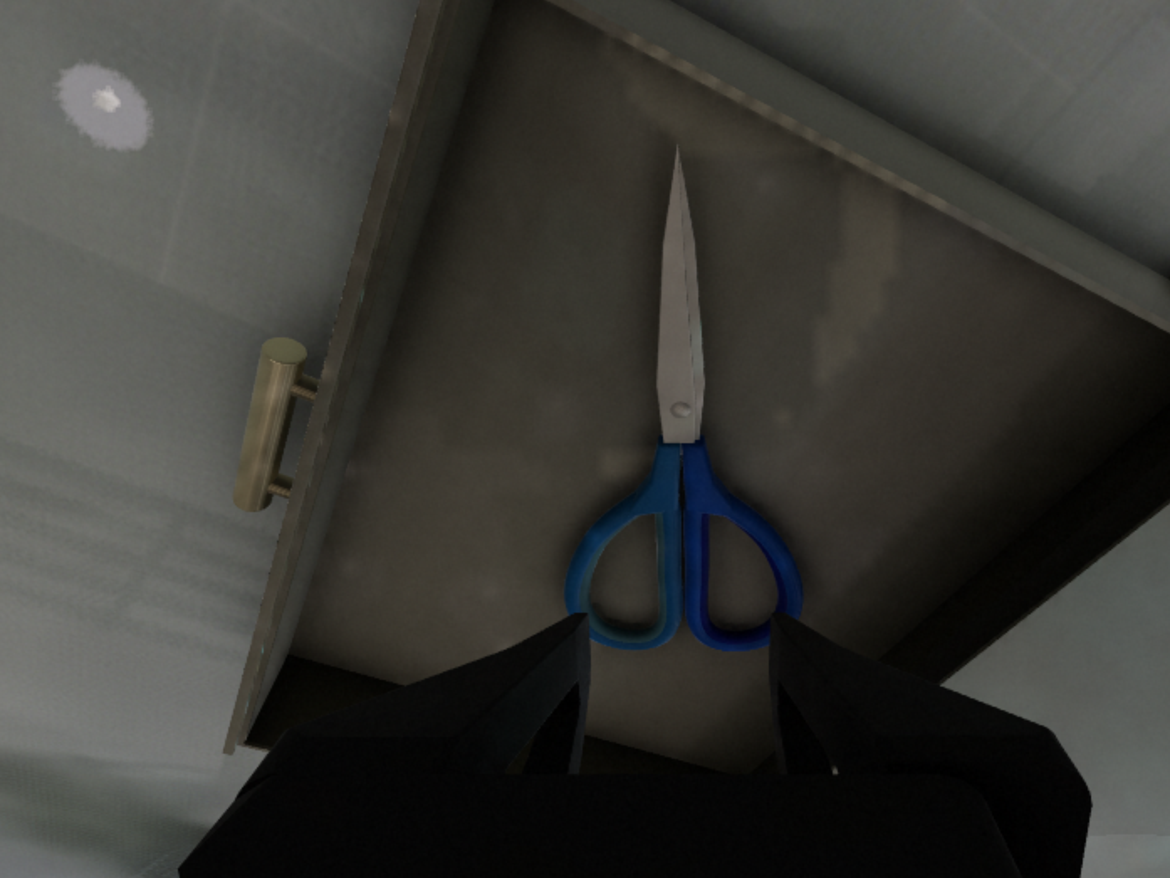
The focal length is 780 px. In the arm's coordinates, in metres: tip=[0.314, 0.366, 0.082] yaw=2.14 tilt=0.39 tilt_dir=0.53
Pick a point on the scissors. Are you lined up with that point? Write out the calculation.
Scissors: pixel (679, 244)
Spot straight below the gripper: (685, 474)
Offset right in the image ≈ -0.001 m
Offset up in the image ≈ 0.061 m
Image right, in the arm's axes = (cos(yaw), sin(yaw)) = (cos(2.14), sin(2.14)) = (-0.539, 0.842)
Image up, in the arm's axes = (-sin(yaw), cos(yaw)) = (-0.842, -0.539)
Move = offset right × image right + offset up × image up = -0.001 × (-0.539, 0.842) + 0.061 × (-0.842, -0.539) = (-0.051, -0.034) m
Target = tip + move = (0.314, 0.366) + (-0.051, -0.034) = (0.263, 0.332) m
Length of the move = √((-0.051)² + (-0.034)²) = 0.061 m
Lined up (within 0.02 m)? 0.061 ≥ 0.02, so no
